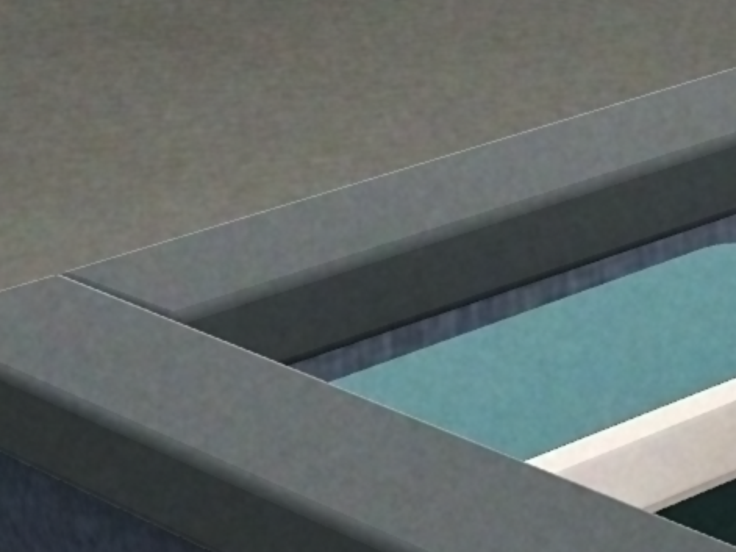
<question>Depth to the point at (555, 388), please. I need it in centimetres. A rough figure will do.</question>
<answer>About 98 centimeters</answer>
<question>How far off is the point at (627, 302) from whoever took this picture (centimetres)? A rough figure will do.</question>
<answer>About 104 centimeters</answer>
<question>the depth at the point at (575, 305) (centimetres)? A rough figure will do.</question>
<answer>About 104 centimeters</answer>
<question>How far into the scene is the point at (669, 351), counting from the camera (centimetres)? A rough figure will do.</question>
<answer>About 100 centimeters</answer>
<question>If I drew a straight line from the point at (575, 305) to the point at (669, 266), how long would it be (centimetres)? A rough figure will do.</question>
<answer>About 4 centimeters</answer>
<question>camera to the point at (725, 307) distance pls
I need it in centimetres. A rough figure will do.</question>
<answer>About 103 centimeters</answer>
